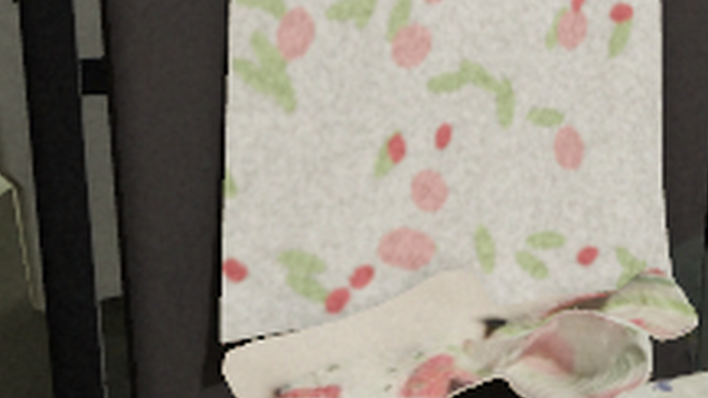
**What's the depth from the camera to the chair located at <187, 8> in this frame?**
0.372 metres

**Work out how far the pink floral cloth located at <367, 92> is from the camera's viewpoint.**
0.394 metres

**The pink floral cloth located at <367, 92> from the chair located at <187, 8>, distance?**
0.085 metres

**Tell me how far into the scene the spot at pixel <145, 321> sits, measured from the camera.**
0.404 metres

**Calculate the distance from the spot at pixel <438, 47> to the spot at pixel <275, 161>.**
0.089 metres

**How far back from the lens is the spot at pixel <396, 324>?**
0.403 metres

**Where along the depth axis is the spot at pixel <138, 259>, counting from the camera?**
0.396 metres

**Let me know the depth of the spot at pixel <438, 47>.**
0.395 metres

